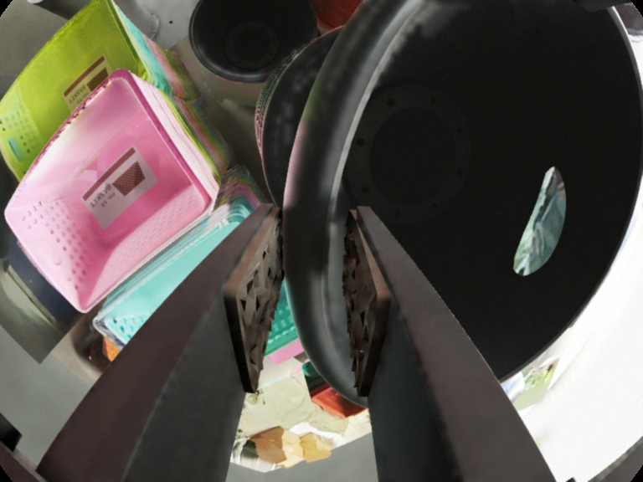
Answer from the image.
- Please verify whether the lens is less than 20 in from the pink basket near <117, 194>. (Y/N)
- Y
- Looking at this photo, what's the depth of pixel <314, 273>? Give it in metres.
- around 0.077 m
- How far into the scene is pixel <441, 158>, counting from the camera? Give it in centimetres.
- around 26.2 cm
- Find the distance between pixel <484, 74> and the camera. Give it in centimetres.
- around 17.9 cm
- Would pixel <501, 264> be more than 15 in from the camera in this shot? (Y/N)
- N
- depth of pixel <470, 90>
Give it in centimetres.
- around 21.3 cm
